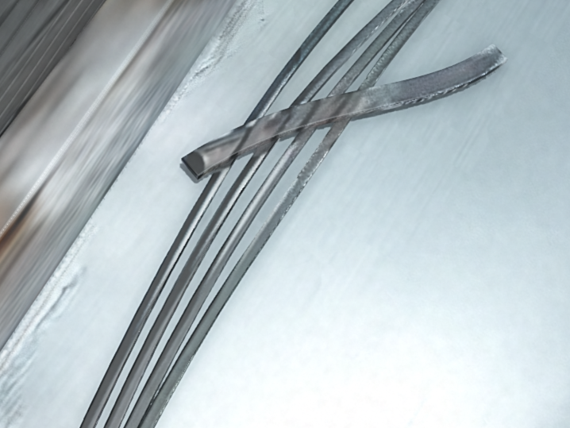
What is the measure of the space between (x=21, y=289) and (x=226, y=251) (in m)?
0.118

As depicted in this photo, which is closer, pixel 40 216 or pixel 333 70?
pixel 40 216

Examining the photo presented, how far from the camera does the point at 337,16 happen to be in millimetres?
570

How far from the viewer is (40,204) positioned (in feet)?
1.364

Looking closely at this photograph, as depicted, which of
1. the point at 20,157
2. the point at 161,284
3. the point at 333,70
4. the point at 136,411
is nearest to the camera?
the point at 20,157

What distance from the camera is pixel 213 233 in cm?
49.0

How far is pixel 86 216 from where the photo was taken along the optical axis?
0.477 meters

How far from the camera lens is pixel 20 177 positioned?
0.406 meters

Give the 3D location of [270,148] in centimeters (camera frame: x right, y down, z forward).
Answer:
(-0.9, -4.2, 51.9)

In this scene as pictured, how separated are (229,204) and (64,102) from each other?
119 mm

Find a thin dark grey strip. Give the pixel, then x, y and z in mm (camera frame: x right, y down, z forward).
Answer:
(183, 364), at (-57, 85, 454)

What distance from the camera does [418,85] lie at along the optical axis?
54.6 cm

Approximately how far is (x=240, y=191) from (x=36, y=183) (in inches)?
5.40

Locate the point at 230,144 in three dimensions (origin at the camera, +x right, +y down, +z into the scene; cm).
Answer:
(-3.4, -4.3, 50.9)

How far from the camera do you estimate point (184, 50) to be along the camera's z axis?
51.2cm

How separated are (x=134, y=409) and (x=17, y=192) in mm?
133

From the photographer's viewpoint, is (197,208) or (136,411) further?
(197,208)

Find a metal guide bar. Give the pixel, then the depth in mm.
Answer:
[125, 47], 445 mm

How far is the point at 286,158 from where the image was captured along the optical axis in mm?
517
